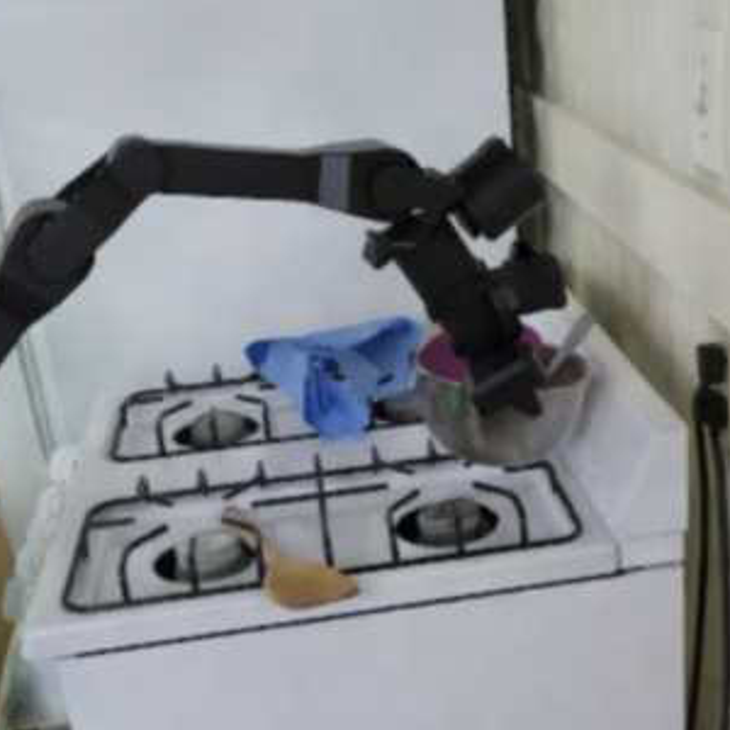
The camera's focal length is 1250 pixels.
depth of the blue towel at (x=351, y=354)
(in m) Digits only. 1.46
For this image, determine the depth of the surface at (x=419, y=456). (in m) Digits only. 1.31
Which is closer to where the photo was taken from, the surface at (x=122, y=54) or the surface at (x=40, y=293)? surface at (x=40, y=293)
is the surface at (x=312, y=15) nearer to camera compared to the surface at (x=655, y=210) no
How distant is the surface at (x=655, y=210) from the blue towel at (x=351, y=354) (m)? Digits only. 0.42
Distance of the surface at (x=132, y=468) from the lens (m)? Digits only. 1.37
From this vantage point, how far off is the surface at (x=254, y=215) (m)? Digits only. 1.65
